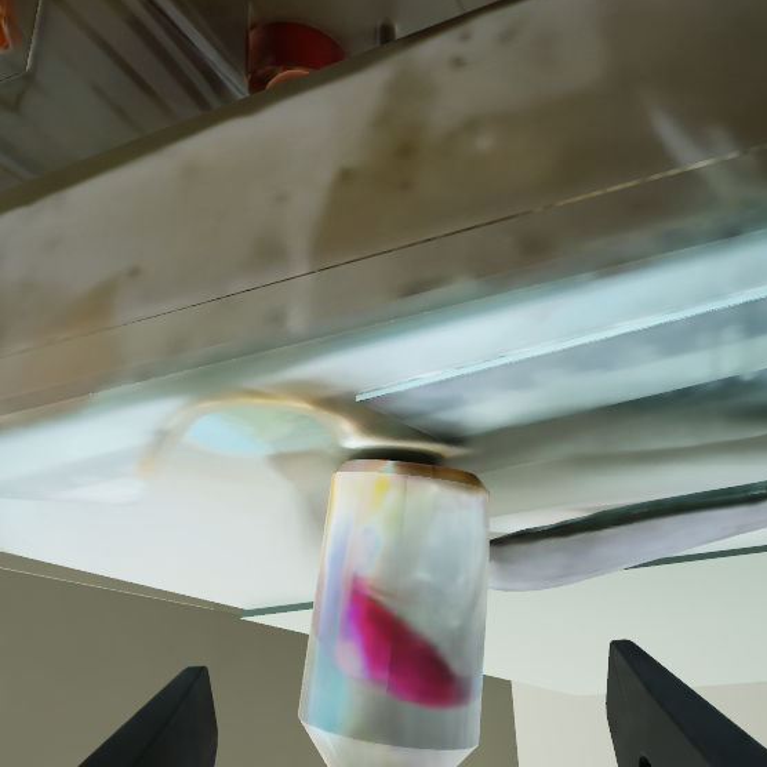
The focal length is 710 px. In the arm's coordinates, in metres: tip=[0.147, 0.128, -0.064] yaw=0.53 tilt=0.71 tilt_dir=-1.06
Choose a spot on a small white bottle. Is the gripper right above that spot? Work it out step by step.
Small white bottle: pixel (415, 520)
Where the gripper would land: (407, 474)
Error right in the picture: about 0.001 m
Error up in the picture: about 0.014 m (measured in the arm's xy plane; from this camera angle, the point appears below the landing spot)
Picture right, in the arm's axes = (cos(yaw), sin(yaw)) = (cos(0.53), sin(0.53)) = (0.863, 0.506)
Picture up, in the arm's axes = (-sin(yaw), cos(yaw)) = (-0.506, 0.863)
Move = error right * picture right + error up * picture up = 0.001 * (0.863, 0.506) + 0.014 * (-0.506, 0.863) = (-0.006, 0.013) m
Target = tip + move = (0.147, 0.128) + (-0.006, 0.013) = (0.141, 0.141) m
Distance to move = sqrt((-0.006)^2 + 0.013^2) = 0.014 m
Lined up (within 0.02 m)? 0.014 < 0.02, so yes
